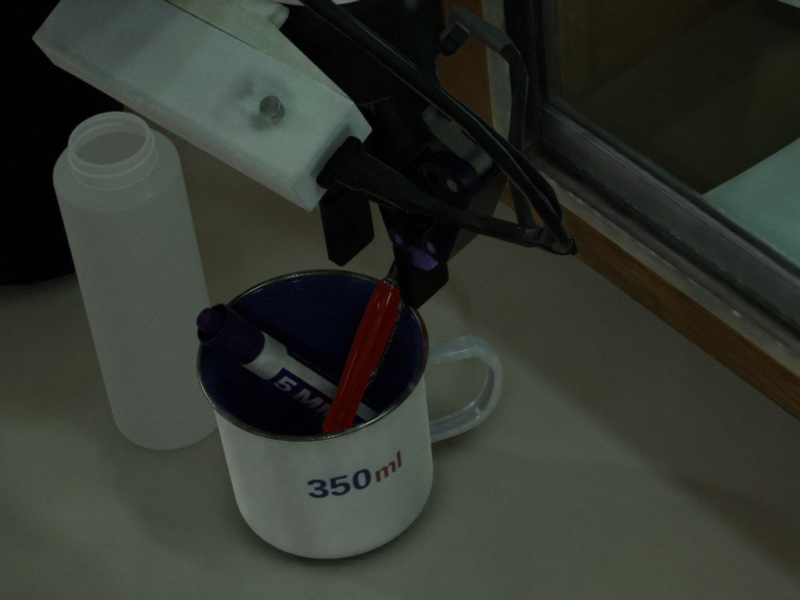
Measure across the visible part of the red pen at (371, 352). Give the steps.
True span ≈ 1.5 cm
Edge pixels: (352, 345), (385, 358)
Span in pixels = √((385 − 352)² + (358 − 345)²) = 35 px
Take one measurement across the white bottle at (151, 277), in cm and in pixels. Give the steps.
True span ≈ 5.2 cm
Edge pixels: (82, 295), (201, 265)
Span in pixels = √((201 − 82)² + (295 − 265)²) = 123 px
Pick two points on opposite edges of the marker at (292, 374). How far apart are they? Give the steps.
True span ≈ 1.7 cm
Edge pixels: (282, 391), (303, 358)
Span in pixels = √((303 − 282)² + (391 − 358)²) = 39 px
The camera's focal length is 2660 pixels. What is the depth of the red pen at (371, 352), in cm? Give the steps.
Depth = focal length × true span ÷ span in pixels = 2660 × 1.5 ÷ 35 = 114.0 cm
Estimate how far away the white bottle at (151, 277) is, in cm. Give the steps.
Depth = focal length × true span ÷ span in pixels = 2660 × 5.2 ÷ 123 = 112.5 cm
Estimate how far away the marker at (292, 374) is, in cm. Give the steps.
Depth = focal length × true span ÷ span in pixels = 2660 × 1.7 ÷ 39 = 115.9 cm
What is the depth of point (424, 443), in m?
1.13
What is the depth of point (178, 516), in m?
1.17
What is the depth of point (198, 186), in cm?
131.4
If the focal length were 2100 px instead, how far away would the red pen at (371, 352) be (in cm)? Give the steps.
Depth = focal length × true span ÷ span in pixels = 2100 × 1.5 ÷ 35 = 90.0 cm
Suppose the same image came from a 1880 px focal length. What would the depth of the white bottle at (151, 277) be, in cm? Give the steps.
Depth = focal length × true span ÷ span in pixels = 1880 × 5.2 ÷ 123 = 79.5 cm
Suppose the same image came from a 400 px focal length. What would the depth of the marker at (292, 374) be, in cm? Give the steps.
Depth = focal length × true span ÷ span in pixels = 400 × 1.7 ÷ 39 = 17.4 cm
